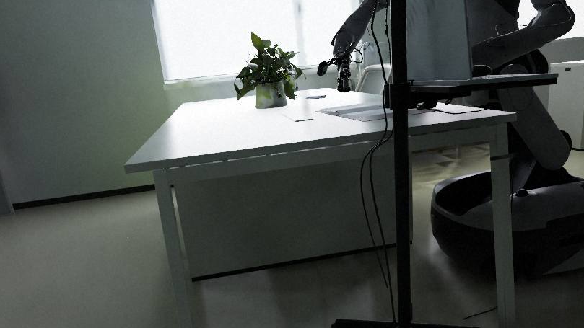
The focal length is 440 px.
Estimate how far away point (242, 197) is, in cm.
204.7
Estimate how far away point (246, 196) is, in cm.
205.0
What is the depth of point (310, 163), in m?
1.303
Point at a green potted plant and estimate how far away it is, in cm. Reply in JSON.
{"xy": [273, 94], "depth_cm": 232.3}
